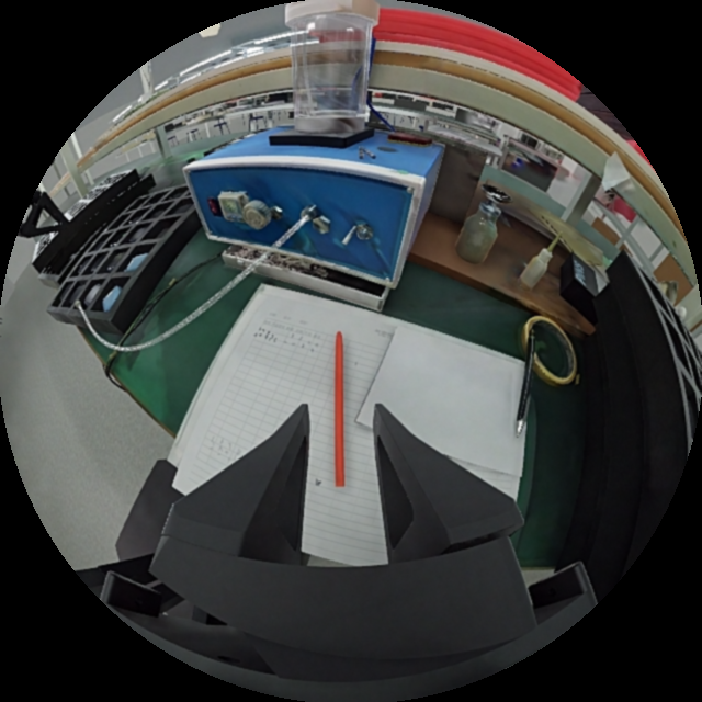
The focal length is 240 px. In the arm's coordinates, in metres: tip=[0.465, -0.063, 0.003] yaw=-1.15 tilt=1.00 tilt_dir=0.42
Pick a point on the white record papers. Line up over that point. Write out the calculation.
White record papers: pixel (188, 429)
Going straight down, the gripper lands at: (340, 436)
Offset right in the picture ≈ -0.136 m
Offset up in the picture ≈ -0.002 m
Picture right, in the arm's axes = (cos(yaw), sin(yaw)) = (cos(-1.15), sin(-1.15)) = (0.408, -0.913)
Picture up, in the arm's axes = (-sin(yaw), cos(yaw)) = (0.913, 0.408)
Move = offset right × picture right + offset up × picture up = -0.136 × (0.408, -0.913) + (-0.002) × (0.913, 0.408) = (-0.057, 0.123) m
New position = tip + move = (0.465, -0.063) + (-0.057, 0.123) = (0.408, 0.060) m
Distance to move = √((-0.057)² + 0.123²) = 0.136 m
Already lined up (within 0.02 m)? 0.136 ≥ 0.02, so no
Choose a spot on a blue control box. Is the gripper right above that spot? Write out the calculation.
Blue control box: pixel (272, 197)
Going straight down, the gripper lands at: (340, 436)
Offset right in the picture ≈ -0.062 m
Offset up in the picture ≈ 0.176 m
Picture right, in the arm's axes = (cos(yaw), sin(yaw)) = (cos(-1.15), sin(-1.15)) = (0.408, -0.913)
Picture up, in the arm's axes = (-sin(yaw), cos(yaw)) = (0.913, 0.408)
Move = offset right × picture right + offset up × picture up = -0.062 × (0.408, -0.913) + 0.176 × (0.913, 0.408) = (0.135, 0.128) m
New position = tip + move = (0.465, -0.063) + (0.135, 0.128) = (0.600, 0.065) m
Distance to move = √(0.135² + 0.128²) = 0.186 m
Lined up (within 0.02 m)? 0.186 ≥ 0.02, so no
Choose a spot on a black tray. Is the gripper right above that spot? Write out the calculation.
Black tray: pixel (129, 304)
Going straight down, the gripper lands at: (340, 436)
Offset right in the picture ≈ -0.265 m
Offset up in the picture ≈ 0.130 m
Picture right, in the arm's axes = (cos(yaw), sin(yaw)) = (cos(-1.15), sin(-1.15)) = (0.408, -0.913)
Picture up, in the arm's axes = (-sin(yaw), cos(yaw)) = (0.913, 0.408)
Move = offset right × picture right + offset up × picture up = -0.265 × (0.408, -0.913) + 0.130 × (0.913, 0.408) = (0.011, 0.295) m
New position = tip + move = (0.465, -0.063) + (0.011, 0.295) = (0.476, 0.232) m
Distance to move = √(0.011² + 0.295²) = 0.295 m
Lined up (within 0.02 m)? 0.295 ≥ 0.02, so no
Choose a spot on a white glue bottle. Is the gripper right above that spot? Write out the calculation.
White glue bottle: pixel (541, 261)
Going straight down, the gripper lands at: (340, 436)
Offset right in the picture ≈ 0.241 m
Offset up in the picture ≈ 0.168 m
Picture right, in the arm's axes = (cos(yaw), sin(yaw)) = (cos(-1.15), sin(-1.15)) = (0.408, -0.913)
Picture up, in the arm's axes = (-sin(yaw), cos(yaw)) = (0.913, 0.408)
Move = offset right × picture right + offset up × picture up = 0.241 × (0.408, -0.913) + 0.168 × (0.913, 0.408) = (0.252, -0.151) m
New position = tip + move = (0.465, -0.063) + (0.252, -0.151) = (0.717, -0.214) m
Distance to move = √(0.252² + (-0.151)²) = 0.294 m
Lined up (within 0.02 m)? 0.294 ≥ 0.02, so no
